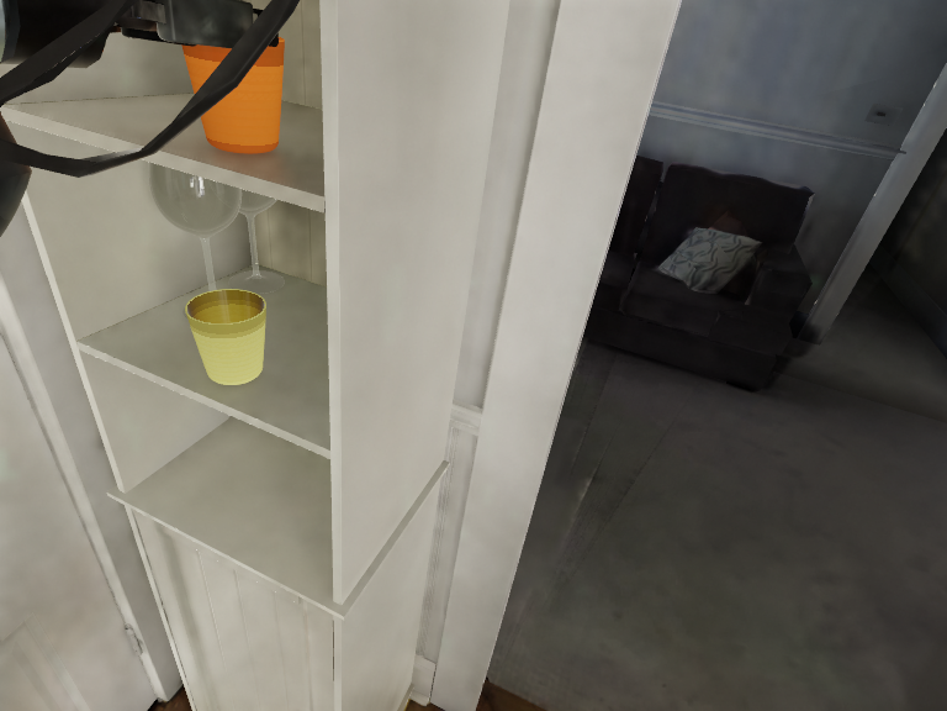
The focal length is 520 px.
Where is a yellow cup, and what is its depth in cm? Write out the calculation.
Pixel: (237, 353)
Endpoints: (225, 288), (225, 384)
Apparent size = 384 − 288 = 96 px
Physical size ≈ 10.5 cm
Distance from the camera = focal length × physical size ÷ apparent size = 520 × 10.5 ÷ 96 = 56.9 cm
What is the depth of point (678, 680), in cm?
145.2
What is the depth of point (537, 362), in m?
0.733
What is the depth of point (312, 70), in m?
0.635
